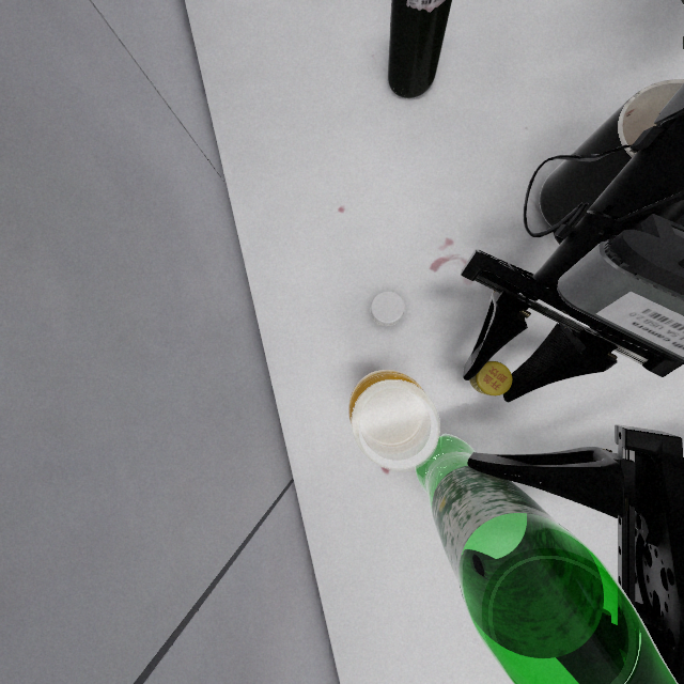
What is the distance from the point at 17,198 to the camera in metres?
0.106

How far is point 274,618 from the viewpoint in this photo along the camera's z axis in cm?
19.5

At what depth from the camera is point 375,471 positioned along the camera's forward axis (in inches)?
11.09

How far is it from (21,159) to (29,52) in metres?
0.070

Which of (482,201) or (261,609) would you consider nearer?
(261,609)

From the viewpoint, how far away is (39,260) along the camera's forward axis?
107mm

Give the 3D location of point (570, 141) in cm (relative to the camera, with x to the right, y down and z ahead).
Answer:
(26.9, -23.6, 30.1)

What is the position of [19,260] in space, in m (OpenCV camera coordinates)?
(-0.127, -0.032, 0.101)

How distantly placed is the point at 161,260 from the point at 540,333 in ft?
1.190

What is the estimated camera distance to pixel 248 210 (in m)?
0.338

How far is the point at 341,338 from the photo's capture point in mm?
304

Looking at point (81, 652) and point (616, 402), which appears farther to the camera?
point (616, 402)

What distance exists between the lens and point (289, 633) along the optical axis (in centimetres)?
20.9

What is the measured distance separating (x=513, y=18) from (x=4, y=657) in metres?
0.649

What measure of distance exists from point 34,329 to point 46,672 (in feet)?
0.371

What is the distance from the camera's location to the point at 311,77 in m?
0.352

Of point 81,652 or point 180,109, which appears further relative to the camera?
point 180,109
